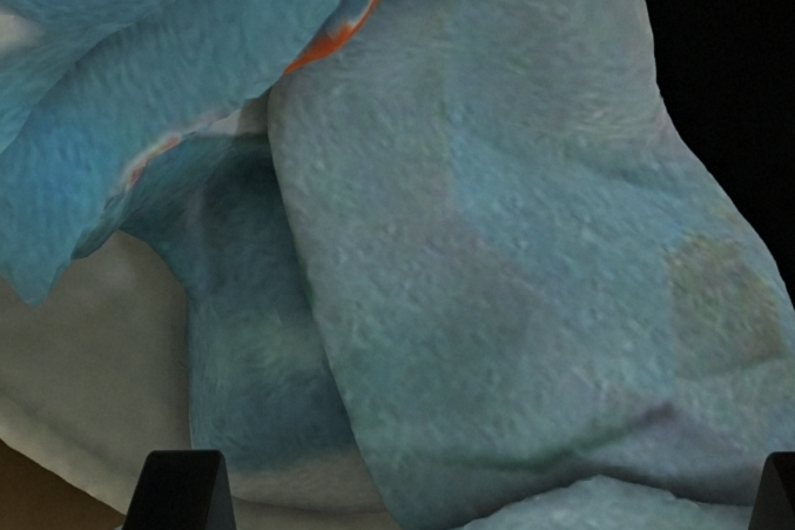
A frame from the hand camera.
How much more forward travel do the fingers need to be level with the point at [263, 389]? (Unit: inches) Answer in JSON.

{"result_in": 3.4}

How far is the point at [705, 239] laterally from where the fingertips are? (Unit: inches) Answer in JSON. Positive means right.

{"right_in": 1.6}

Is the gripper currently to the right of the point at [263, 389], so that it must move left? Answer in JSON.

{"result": true}

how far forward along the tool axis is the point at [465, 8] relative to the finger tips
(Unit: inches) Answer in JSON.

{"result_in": 3.0}

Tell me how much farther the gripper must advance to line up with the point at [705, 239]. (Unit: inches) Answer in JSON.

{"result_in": 2.9}

